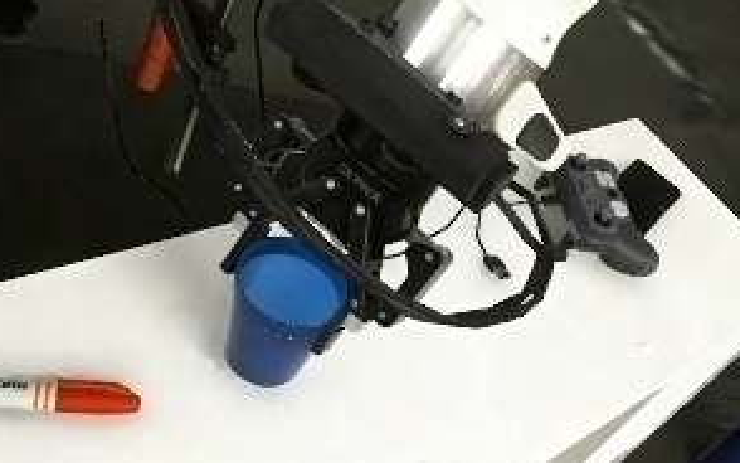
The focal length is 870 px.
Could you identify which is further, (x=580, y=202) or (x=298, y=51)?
(x=580, y=202)

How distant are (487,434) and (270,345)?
7.97 inches

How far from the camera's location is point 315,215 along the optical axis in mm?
548

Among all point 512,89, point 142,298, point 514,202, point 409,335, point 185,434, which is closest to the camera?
point 512,89

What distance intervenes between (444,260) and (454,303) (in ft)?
0.772

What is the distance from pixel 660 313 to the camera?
847mm

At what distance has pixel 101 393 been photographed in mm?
550

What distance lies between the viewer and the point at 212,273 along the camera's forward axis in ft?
2.226

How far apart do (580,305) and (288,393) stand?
1.051 ft

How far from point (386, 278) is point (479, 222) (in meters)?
0.131

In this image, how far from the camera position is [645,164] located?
1.013m

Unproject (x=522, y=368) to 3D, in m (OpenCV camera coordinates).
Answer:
(0.129, 0.115, 0.725)

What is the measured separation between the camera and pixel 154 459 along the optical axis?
552 millimetres

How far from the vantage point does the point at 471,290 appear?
770 mm

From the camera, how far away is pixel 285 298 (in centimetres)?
62.3

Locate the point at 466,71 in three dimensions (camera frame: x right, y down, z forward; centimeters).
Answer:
(5.3, -8.5, 48.3)

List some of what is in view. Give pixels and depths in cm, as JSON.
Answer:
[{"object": "game controller", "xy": [597, 177], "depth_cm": 88.7}]

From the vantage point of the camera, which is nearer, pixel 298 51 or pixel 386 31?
pixel 298 51
